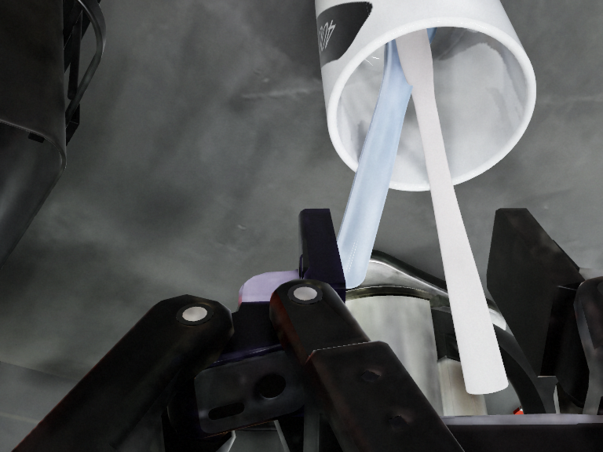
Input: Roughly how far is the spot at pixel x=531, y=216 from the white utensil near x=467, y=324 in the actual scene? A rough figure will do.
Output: 16 centimeters
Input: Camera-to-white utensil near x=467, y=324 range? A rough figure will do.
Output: 31 centimeters
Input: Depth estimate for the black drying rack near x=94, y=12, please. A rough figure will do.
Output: 24 centimeters
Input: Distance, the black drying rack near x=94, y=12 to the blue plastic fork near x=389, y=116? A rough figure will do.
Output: 14 centimeters
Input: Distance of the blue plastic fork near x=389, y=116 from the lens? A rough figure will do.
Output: 33 centimeters
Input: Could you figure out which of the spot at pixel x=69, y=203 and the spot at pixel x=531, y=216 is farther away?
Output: the spot at pixel x=69, y=203
